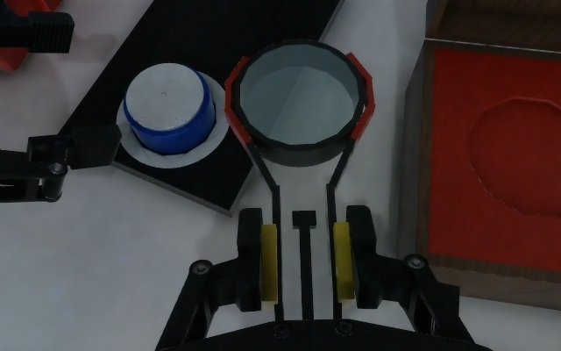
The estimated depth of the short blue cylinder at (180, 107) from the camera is 24.2 cm.
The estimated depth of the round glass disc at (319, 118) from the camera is 19.4 cm.
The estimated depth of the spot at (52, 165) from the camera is 17.8 cm.
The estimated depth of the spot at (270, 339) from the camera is 12.3 cm.
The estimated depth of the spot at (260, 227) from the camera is 16.4 cm.
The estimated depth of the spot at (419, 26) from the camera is 30.0 cm.
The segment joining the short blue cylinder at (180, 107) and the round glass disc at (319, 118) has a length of 8.1 cm.
